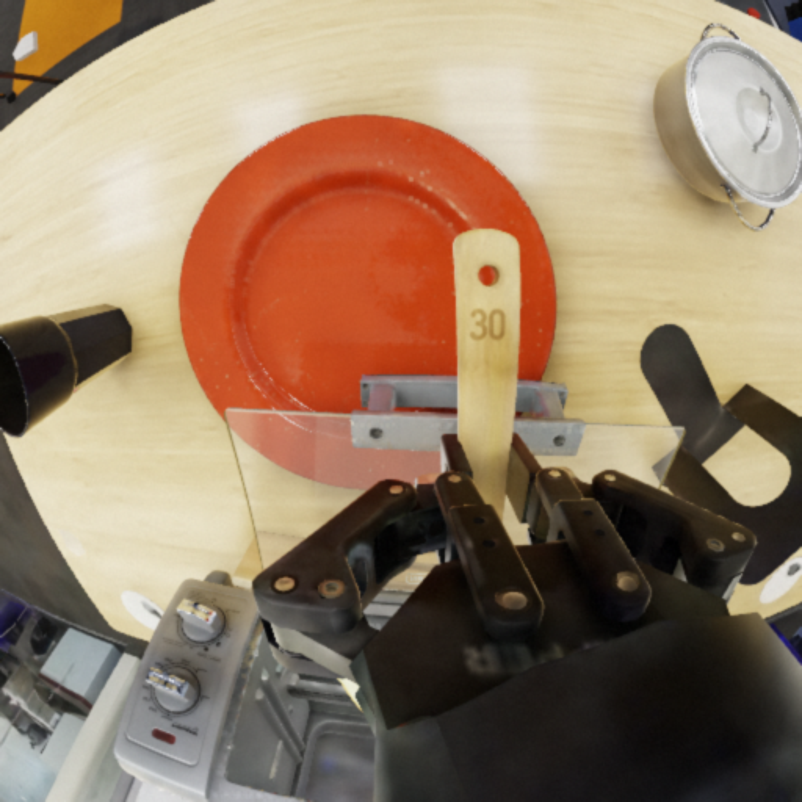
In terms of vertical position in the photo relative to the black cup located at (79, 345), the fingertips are further down.
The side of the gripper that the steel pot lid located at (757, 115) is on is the right.
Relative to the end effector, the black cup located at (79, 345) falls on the left.
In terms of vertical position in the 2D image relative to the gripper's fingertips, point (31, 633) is further down.
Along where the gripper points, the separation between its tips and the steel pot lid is 1.4 inches.
